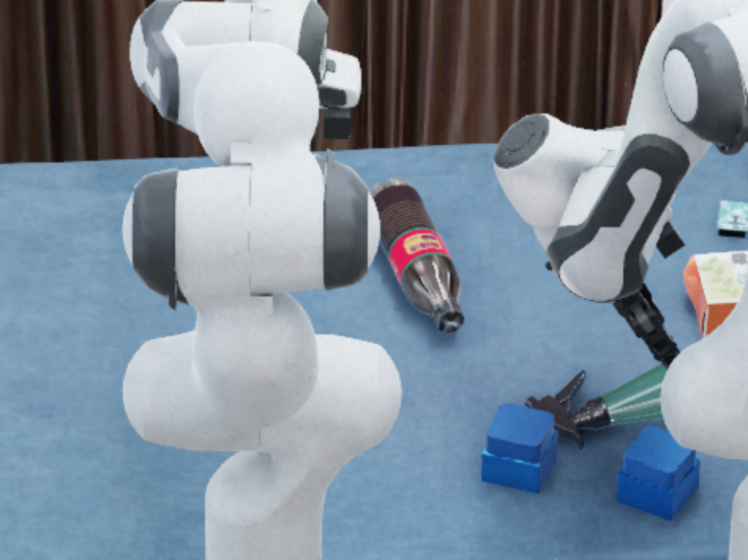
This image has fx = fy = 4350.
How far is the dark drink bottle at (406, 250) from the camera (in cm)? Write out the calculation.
Actual span ≈ 6.3 cm
Endpoints: (388, 260), (440, 234)
Apparent span = √((440 - 388)² + (260 - 234)²) = 58 px
Distance = focal length · actual span / apparent span = 4350 · 6.3 / 58 = 472.5 cm
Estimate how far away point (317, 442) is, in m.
4.01
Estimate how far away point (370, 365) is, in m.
4.01
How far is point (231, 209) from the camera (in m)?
3.71
